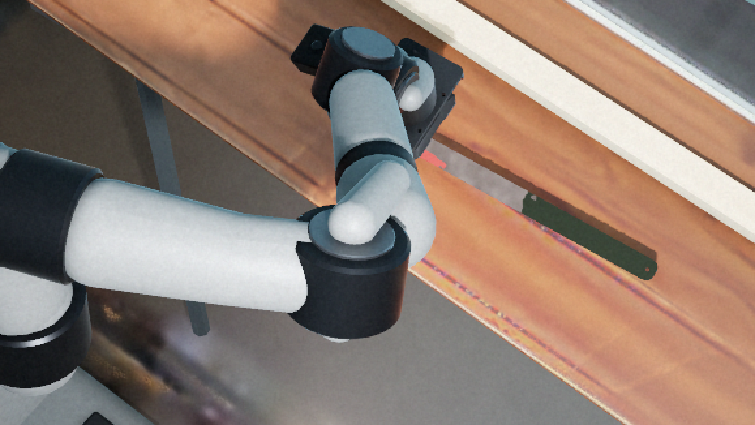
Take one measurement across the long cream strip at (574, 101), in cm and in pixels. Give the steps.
Actual span ≈ 3.8 cm
Endpoints: (564, 118), (585, 84)
Span in the image = √((585 - 564)² + (118 - 84)²) = 40 px
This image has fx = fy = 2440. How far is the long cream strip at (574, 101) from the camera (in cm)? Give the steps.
Depth = focal length · actual span / span in the image = 2440 · 3.8 / 40 = 231.8 cm
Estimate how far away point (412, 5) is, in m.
2.334
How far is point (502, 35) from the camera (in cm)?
231.6
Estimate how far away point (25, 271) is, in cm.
176.0
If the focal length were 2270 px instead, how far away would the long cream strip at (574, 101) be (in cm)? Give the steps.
Depth = focal length · actual span / span in the image = 2270 · 3.8 / 40 = 215.7 cm
